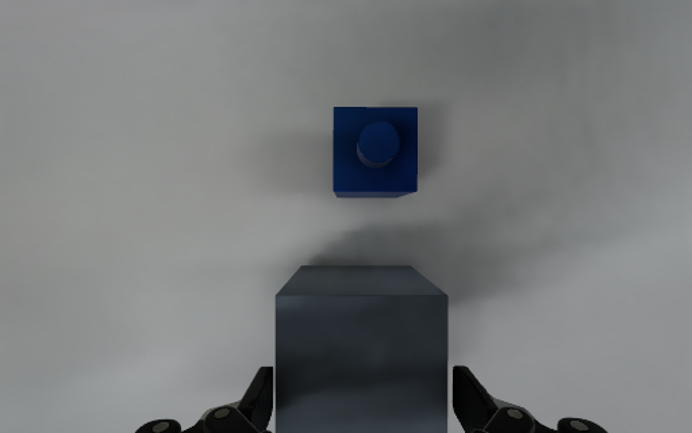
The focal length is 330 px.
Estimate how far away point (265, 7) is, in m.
0.244
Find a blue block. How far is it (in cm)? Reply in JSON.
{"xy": [376, 141], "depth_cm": 15.6}
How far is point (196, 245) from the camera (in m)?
0.245
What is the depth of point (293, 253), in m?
0.245
